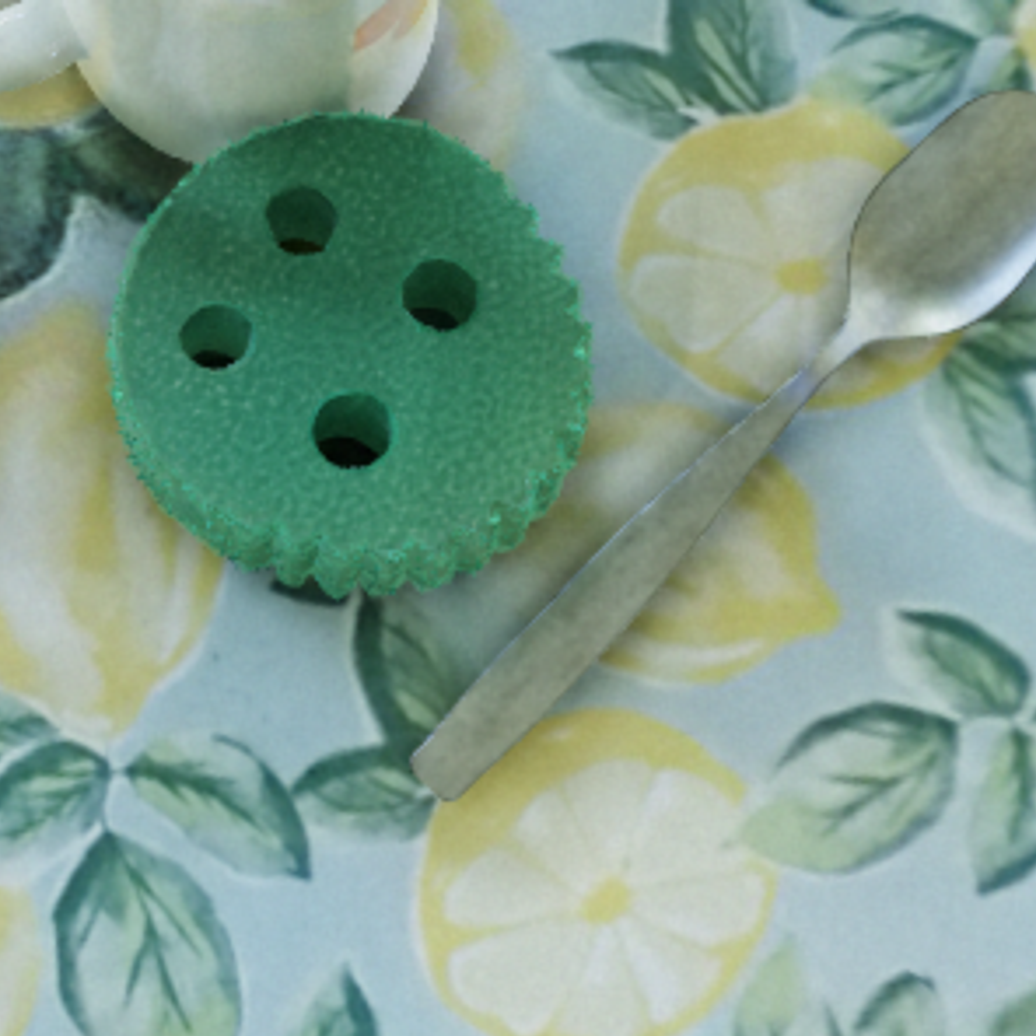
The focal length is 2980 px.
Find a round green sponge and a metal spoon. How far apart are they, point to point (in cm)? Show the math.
Round green sponge: at (456, 484), depth ≈ 61.2 cm
Metal spoon: at (929, 239), depth ≈ 67.2 cm
Difference in the image plane ≈ 11.8 cm
Depth difference = 67.2 − 61.2 = 6.0 cm
Distance = √(difference in the image plane² + depth difference²) = √(11.8² + 6.0²) = 13.2 cm
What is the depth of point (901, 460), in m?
0.665
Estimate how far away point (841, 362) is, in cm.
65.7
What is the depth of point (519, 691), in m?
0.641
